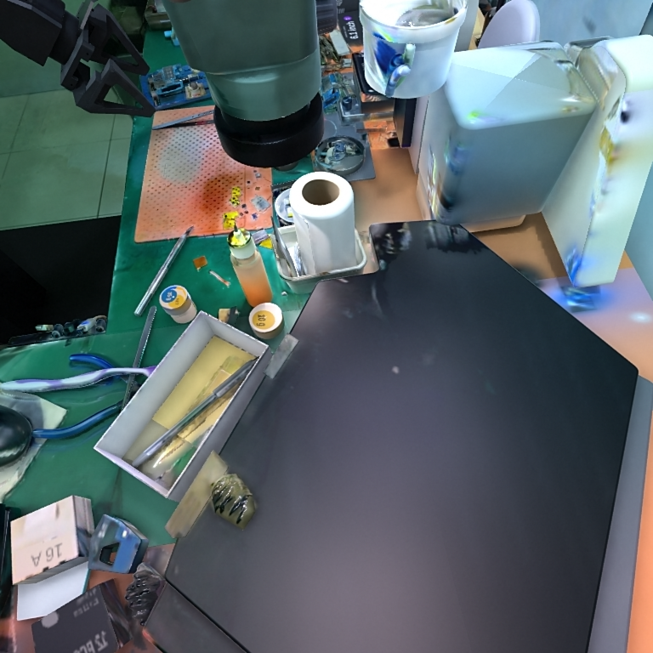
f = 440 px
pixel 131,524 depth:
15.9 inches.
the small blue block @ 119,530 depth:
15.2 inches.
the orange mat @ 198,182 depth:
23.7 inches.
the small box @ 59,536 depth:
14.6 inches.
pixel 445,5 depth:
15.2 inches.
pixel 549,137 depth:
15.7 inches.
closest to lens, pixel 226,146 or pixel 76,309:
Pixel 226,146.
farther object (pixel 557,172 | pixel 93,57):
Pixel 93,57.
